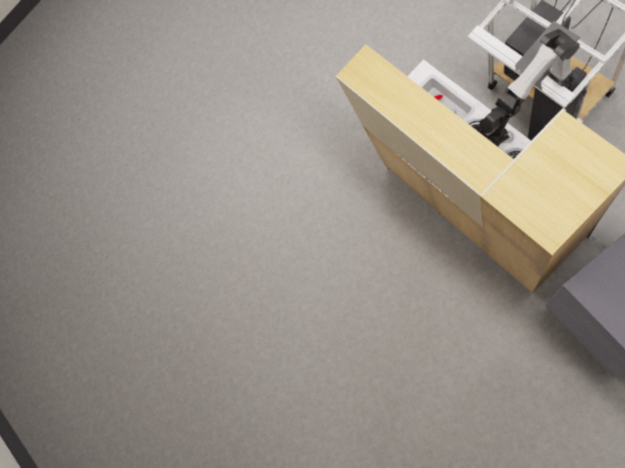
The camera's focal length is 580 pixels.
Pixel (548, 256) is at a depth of 1.80 m.
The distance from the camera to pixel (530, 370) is 2.68 m.
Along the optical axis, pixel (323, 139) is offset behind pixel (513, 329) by 0.51 m.
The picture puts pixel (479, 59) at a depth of 3.08 m.
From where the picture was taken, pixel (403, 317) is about 2.91 m away.
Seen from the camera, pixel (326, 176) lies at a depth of 3.19 m.
